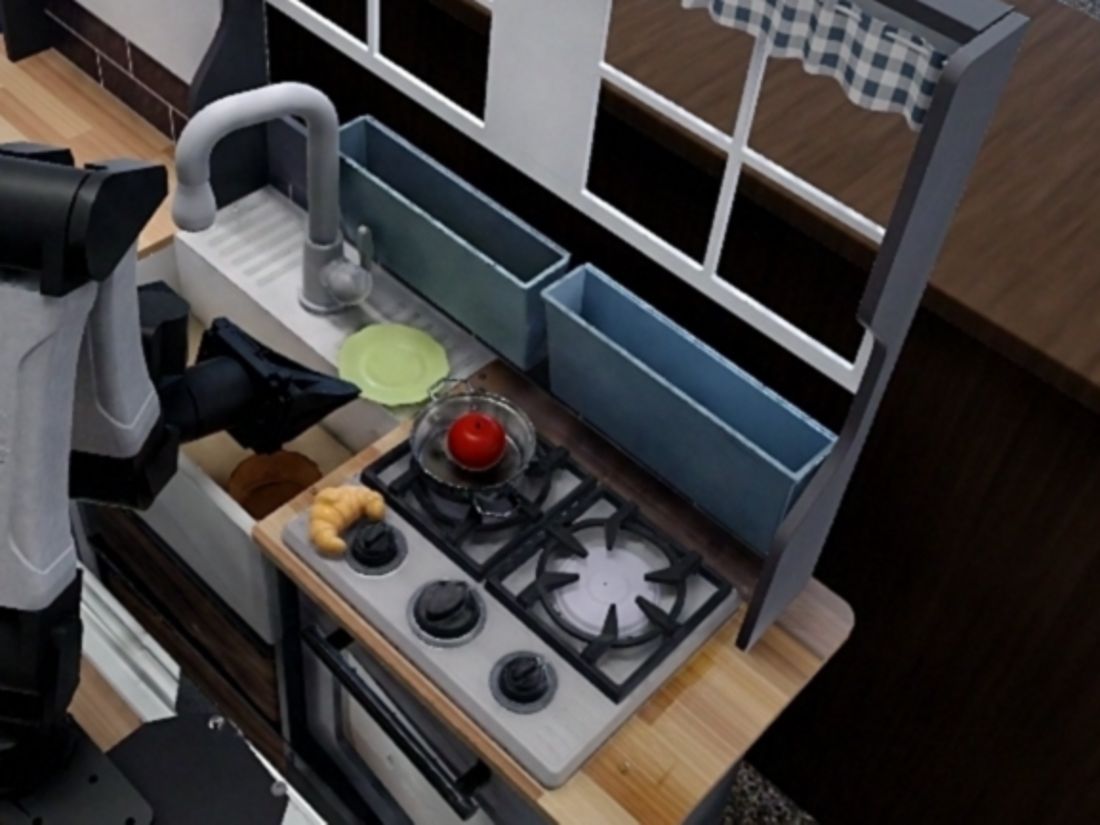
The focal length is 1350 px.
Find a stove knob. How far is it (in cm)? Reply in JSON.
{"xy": [441, 622], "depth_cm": 97.6}
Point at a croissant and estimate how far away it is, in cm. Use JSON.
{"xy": [326, 530], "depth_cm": 101.8}
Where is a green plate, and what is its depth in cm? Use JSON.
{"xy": [386, 349], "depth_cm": 118.9}
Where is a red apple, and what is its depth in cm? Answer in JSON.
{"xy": [479, 442], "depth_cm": 104.4}
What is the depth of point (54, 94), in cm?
142.2
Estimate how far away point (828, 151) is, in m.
1.10
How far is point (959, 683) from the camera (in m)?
1.20
